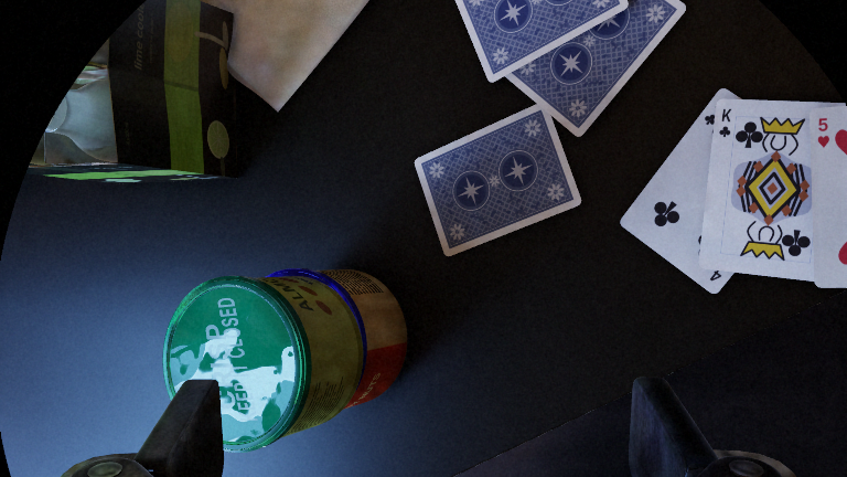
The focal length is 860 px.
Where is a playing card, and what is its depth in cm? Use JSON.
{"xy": [677, 188], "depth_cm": 45.6}
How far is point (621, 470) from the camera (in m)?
0.749
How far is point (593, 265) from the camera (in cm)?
47.6
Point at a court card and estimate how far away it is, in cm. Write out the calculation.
Location: (759, 134)
Endpoints: (761, 274), (781, 100)
Size in pixels = sqrt((781 - 761)^2 + (274 - 100)^2) = 175 px
True size ≈ 8.9 cm
Distance from the camera = focal length * true size / size in pixels = 860 * 8.9 / 175 = 43.7 cm
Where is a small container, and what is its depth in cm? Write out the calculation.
Location: (332, 370)
Endpoints: (303, 277), (327, 420)
Size in pixels = sqrt((327 - 303)^2 + (420 - 277)^2) = 145 px
True size ≈ 7.7 cm
Distance from the camera = focal length * true size / size in pixels = 860 * 7.7 / 145 = 45.7 cm
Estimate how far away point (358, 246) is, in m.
0.540
